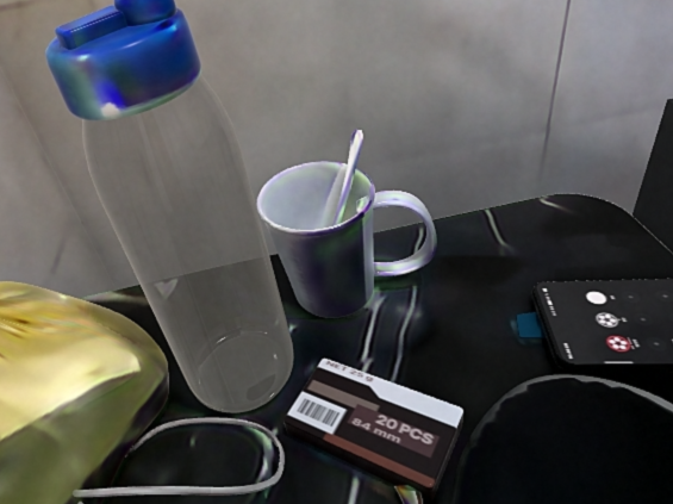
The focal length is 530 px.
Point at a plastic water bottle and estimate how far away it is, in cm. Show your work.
Position in the image: (210, 328)
Edge pixels: (137, 276), (262, 228)
Size in the image = sqrt((262 - 137)^2 + (276 - 228)^2) = 134 px
Real size ≈ 7.4 cm
Depth = focal length * real size / size in the image = 530 * 7.4 / 134 = 29.3 cm
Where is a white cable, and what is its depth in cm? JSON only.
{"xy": [251, 489], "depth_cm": 26.5}
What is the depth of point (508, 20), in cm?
70.8
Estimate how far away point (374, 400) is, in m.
0.33
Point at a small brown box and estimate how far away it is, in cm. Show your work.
Position in the image: (392, 422)
Edge pixels: (285, 414), (441, 477)
Size in the image = sqrt((441 - 285)^2 + (477 - 414)^2) = 168 px
Real size ≈ 9.6 cm
Depth = focal length * real size / size in the image = 530 * 9.6 / 168 = 30.3 cm
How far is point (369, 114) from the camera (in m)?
0.77
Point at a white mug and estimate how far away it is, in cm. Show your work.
Position in the image: (324, 288)
Edge pixels: (280, 259), (417, 198)
Size in the image = sqrt((417 - 280)^2 + (259 - 198)^2) = 150 px
Real size ≈ 10.6 cm
Depth = focal length * real size / size in the image = 530 * 10.6 / 150 = 37.5 cm
